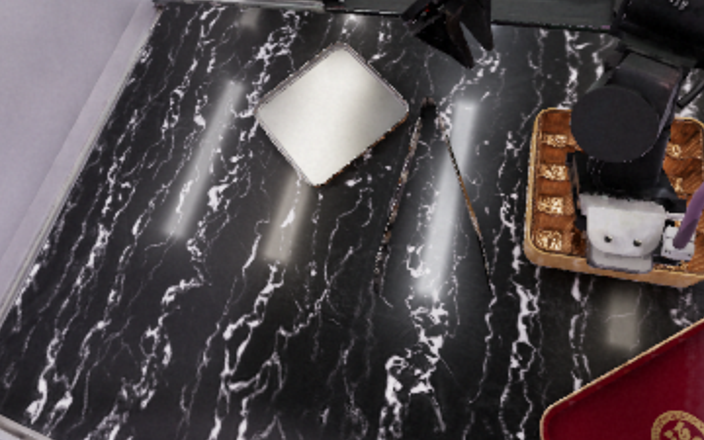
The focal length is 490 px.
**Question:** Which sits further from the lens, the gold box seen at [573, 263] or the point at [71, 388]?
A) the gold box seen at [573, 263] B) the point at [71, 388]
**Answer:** B

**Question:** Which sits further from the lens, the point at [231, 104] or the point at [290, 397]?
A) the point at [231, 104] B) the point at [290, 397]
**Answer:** A

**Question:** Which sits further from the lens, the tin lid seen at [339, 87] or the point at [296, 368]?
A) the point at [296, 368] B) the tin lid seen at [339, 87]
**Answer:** B

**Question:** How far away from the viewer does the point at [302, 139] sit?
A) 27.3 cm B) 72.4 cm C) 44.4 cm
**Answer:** B

